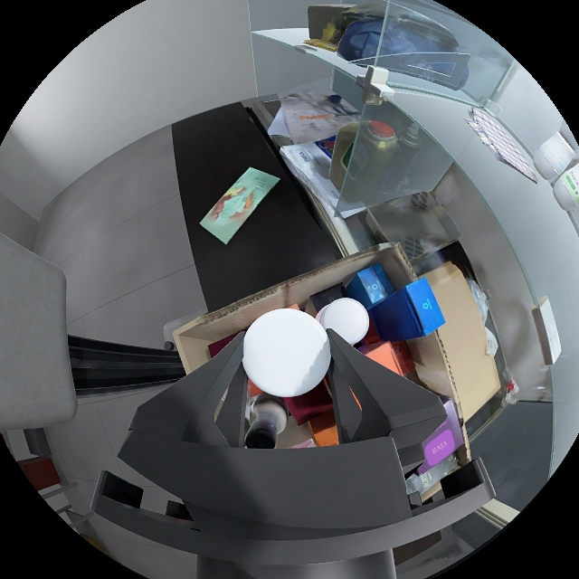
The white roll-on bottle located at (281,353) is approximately 0.043 m in width.
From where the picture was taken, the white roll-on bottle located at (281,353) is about 0.107 m away.
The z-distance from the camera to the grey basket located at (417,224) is 0.460 m.
